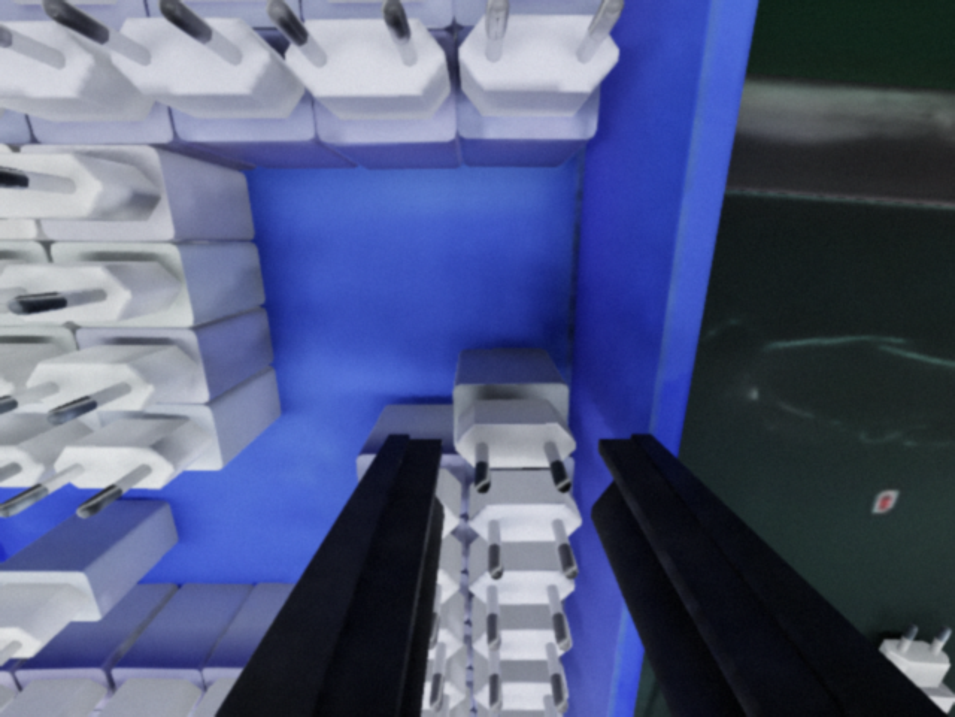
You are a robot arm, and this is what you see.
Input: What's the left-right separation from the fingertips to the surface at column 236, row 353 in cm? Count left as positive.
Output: +9.6
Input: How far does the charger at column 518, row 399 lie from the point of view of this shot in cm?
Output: 12.5
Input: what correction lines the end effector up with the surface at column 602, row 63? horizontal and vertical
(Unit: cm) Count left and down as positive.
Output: -1.7, -8.9
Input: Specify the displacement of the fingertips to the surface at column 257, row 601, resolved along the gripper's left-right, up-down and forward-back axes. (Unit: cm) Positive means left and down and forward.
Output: +11.7, +11.6, +6.8
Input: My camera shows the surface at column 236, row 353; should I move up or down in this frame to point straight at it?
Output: up
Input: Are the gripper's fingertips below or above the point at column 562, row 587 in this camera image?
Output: above
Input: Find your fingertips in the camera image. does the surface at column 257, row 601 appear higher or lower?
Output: lower
